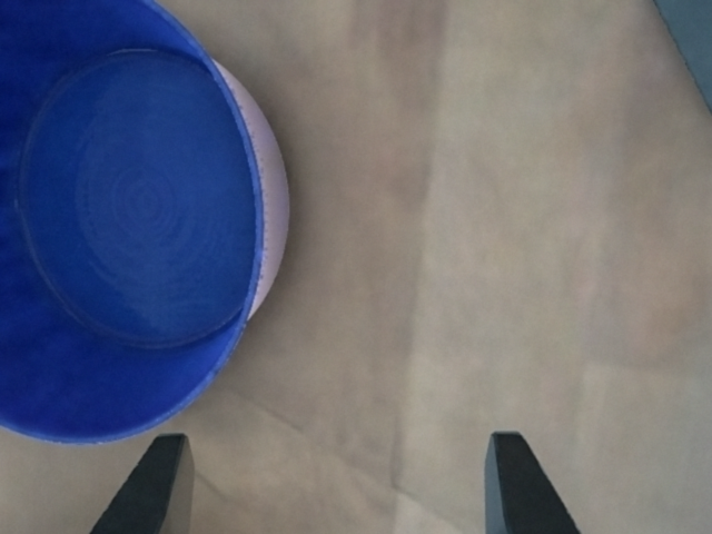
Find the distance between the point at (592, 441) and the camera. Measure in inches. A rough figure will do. 8 in.
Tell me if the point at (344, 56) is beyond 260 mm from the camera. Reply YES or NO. NO.
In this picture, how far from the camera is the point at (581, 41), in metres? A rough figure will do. 0.19 m.
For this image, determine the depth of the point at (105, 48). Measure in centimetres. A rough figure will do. 23 cm.
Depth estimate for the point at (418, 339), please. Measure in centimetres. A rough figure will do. 21 cm.
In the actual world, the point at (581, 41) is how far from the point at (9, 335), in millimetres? 178 mm.
